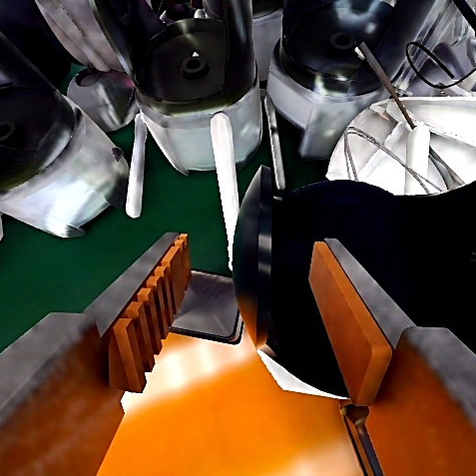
Q1. How far do I need to slide sideways to line up with point <238, 122>? Tell me briefly.
A1. About 0.013 meters left.

Q2. Report the distance point <249, 453> lies ahead of the fingertips along the gripper's heading. Tell me briefly.
A2. About 0.018 meters along the axis.

Q3. Say the move that gets the fingers lined up with point <137, 453>. Tell me briefly.
A3. 0.078 meters left and 0.164 meters down, then it's aligned.

Q4. how far left right up down to get on point <249, 453>
Tell me briefly.
A4. Slide 0.001 meters left and 0.160 meters down.

Q5. What forward distance along the gripper's axis separates the fingertips from point <238, 122>? Tell me briefly.
A5. It's 0.149 meters.

Q6. Robot, how far up or down in your own frame do you need to shift to line up with point <238, 122>? Tell me briefly.
A6. Nudge it 0.043 meters up.

